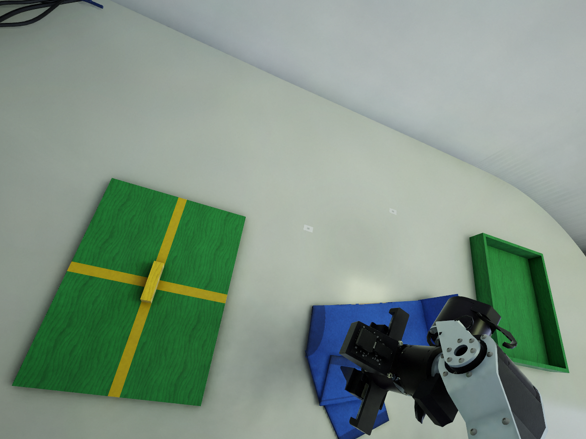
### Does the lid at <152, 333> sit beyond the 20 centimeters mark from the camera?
yes

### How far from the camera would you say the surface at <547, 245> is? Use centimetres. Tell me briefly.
The surface at <547, 245> sits 88.8 centimeters from the camera.

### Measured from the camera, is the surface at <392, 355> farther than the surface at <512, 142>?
no

